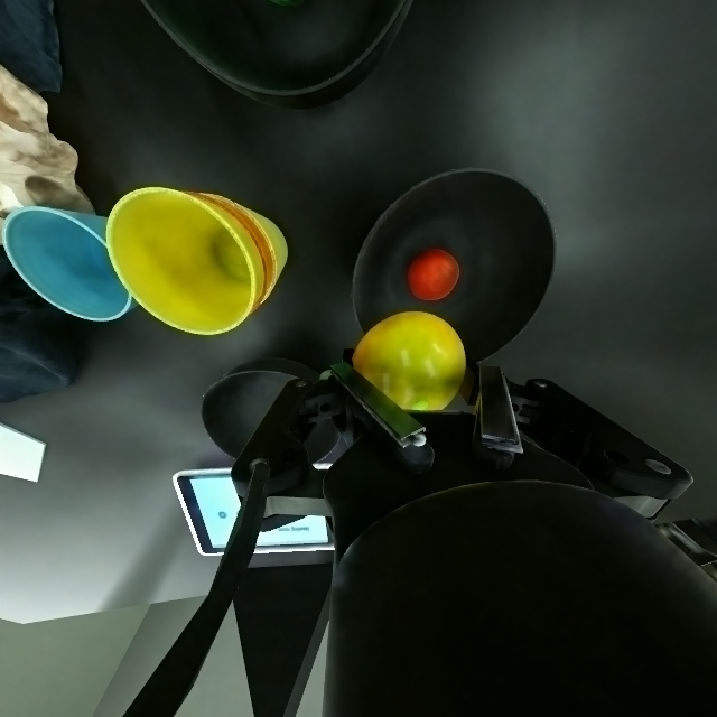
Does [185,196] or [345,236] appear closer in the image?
[185,196]

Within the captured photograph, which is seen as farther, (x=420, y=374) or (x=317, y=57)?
(x=317, y=57)

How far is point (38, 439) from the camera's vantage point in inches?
14.82

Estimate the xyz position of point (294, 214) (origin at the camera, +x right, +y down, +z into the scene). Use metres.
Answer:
(-0.062, -0.139, 0.225)

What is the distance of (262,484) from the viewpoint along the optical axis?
0.06 m

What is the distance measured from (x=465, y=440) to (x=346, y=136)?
0.817 feet

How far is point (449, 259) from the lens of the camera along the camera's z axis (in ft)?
0.70

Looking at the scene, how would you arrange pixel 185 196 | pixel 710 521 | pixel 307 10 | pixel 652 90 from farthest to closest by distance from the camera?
1. pixel 710 521
2. pixel 652 90
3. pixel 307 10
4. pixel 185 196

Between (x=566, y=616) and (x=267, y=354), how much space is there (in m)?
0.31

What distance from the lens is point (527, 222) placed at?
0.19m

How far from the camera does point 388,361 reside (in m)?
0.12

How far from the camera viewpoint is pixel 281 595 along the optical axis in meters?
0.59

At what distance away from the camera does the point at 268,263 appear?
0.509 feet

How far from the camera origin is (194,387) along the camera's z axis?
1.076ft

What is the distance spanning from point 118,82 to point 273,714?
93.9 cm

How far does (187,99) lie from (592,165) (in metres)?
0.35

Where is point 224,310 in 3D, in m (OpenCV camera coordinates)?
(-0.099, -0.035, 0.173)
